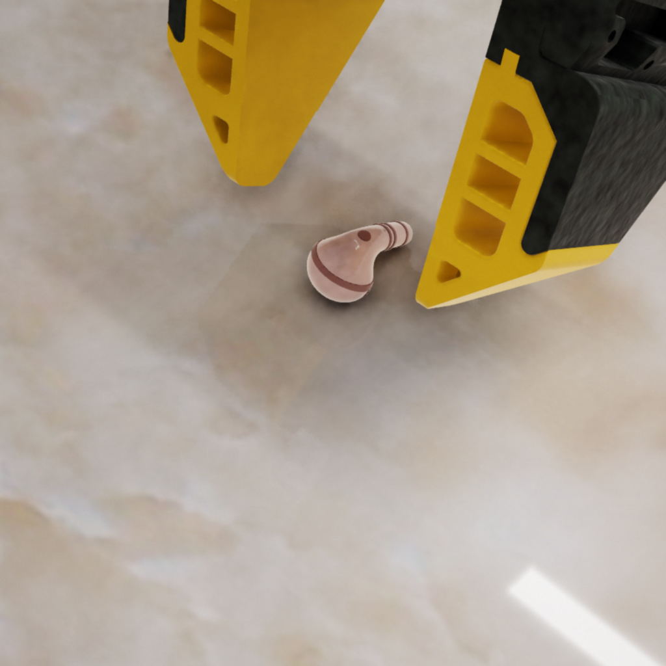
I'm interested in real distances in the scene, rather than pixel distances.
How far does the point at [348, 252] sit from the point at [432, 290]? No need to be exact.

Straight line: 3 centimeters.

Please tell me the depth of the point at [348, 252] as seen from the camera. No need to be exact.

It's 30 centimeters away.

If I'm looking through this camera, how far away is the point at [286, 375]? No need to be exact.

Close to 30 centimeters.

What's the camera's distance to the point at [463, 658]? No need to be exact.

25 centimeters, roughly.

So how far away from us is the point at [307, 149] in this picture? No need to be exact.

About 35 centimeters from the camera.

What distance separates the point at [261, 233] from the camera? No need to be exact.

Estimated at 33 centimeters.

